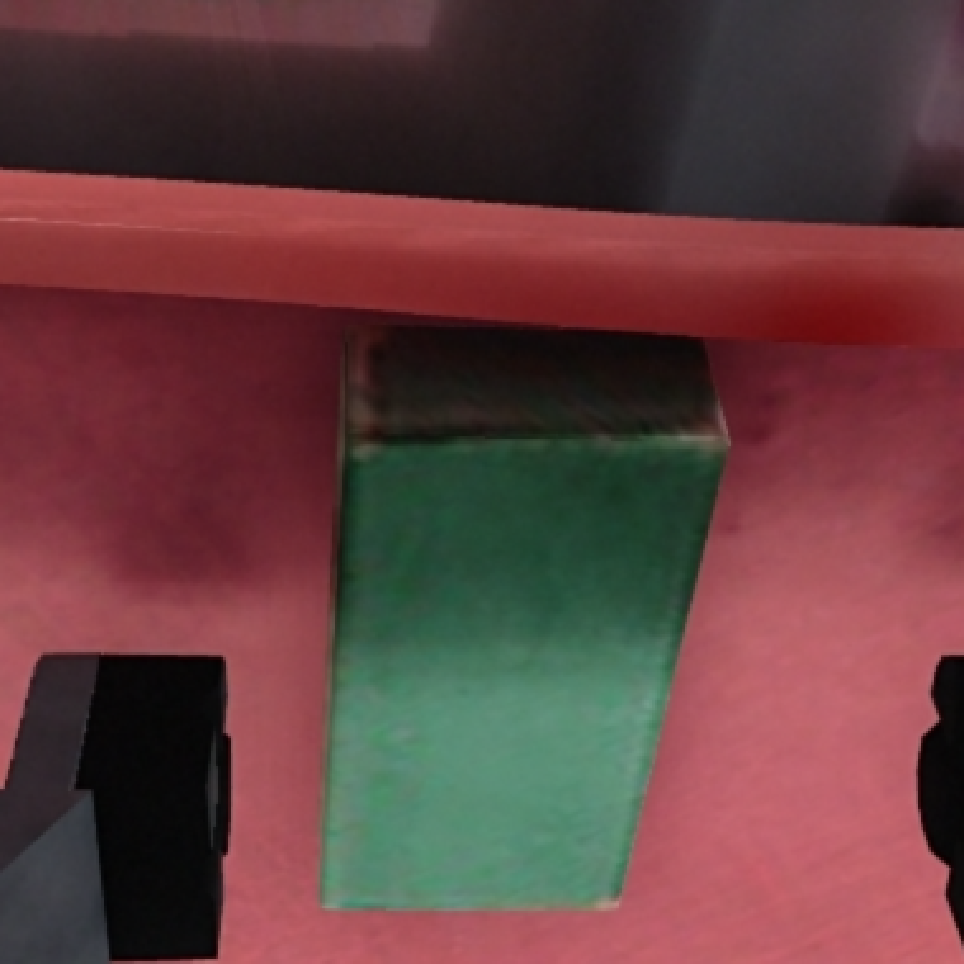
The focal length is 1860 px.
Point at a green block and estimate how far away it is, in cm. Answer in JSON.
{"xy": [566, 564], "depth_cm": 14.7}
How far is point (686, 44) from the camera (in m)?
0.194
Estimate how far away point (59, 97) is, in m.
0.211
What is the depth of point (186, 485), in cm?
15.9
